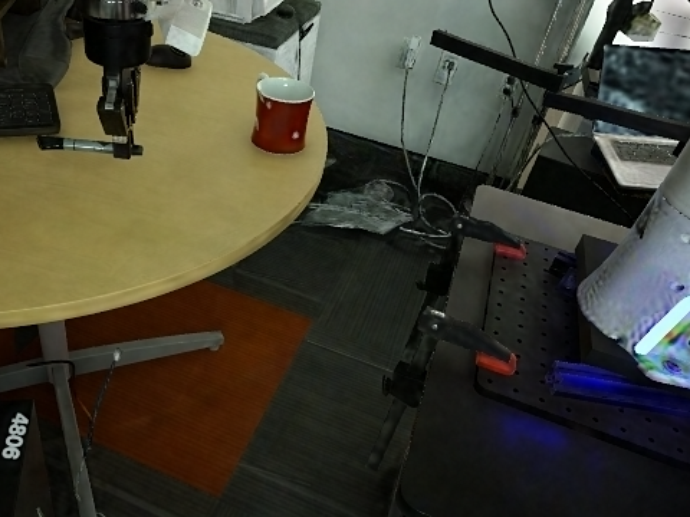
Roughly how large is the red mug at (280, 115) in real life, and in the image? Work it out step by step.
Physical size ≈ 12.9 cm
Edge pixels: (274, 153), (287, 77)
Size in the image = √((287 - 274)² + (153 - 77)²) = 77 px
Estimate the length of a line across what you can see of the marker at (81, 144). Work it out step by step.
Physical size ≈ 6.1 cm
Edge pixels: (63, 143), (111, 148)
Size in the image = √((111 - 63)² + (148 - 143)²) = 48 px
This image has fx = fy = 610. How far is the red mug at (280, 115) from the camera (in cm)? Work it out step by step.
Distance = focal length · physical size / size in the image = 610 · 12.9 / 77 = 102.2 cm
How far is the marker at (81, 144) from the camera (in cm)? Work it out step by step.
Distance = focal length · physical size / size in the image = 610 · 6.1 / 48 = 77.5 cm
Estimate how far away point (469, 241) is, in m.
0.82
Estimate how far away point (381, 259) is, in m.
2.01
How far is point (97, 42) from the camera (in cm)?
66.3
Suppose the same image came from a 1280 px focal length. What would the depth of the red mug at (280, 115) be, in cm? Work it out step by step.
Distance = focal length · physical size / size in the image = 1280 · 12.9 / 77 = 214.4 cm
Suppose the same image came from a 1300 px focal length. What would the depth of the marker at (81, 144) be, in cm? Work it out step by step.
Distance = focal length · physical size / size in the image = 1300 · 6.1 / 48 = 165.2 cm
